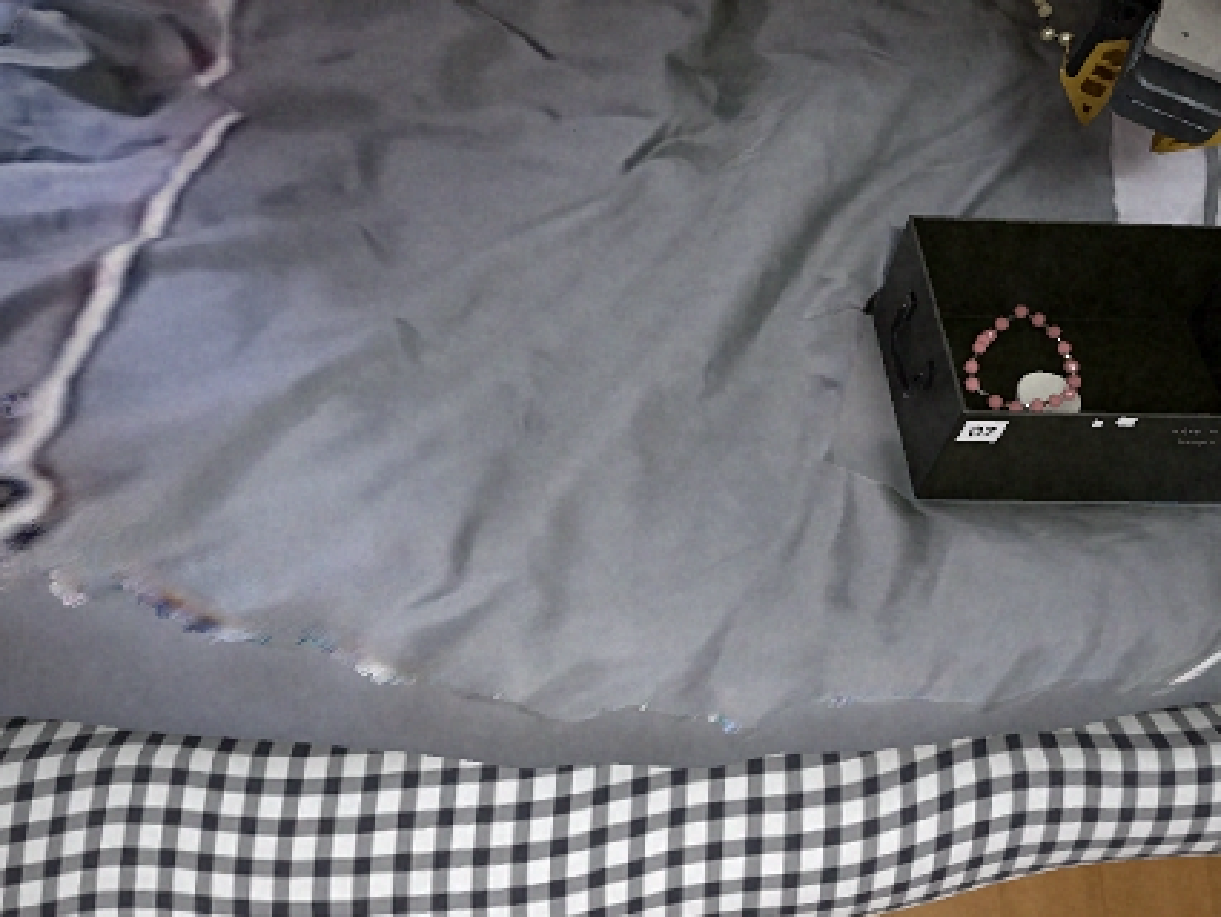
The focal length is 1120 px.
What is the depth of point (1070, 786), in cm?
50.6
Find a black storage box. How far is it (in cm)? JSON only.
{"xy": [1185, 428], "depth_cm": 49.1}
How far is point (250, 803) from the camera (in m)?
0.496
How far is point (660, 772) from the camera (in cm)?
50.6
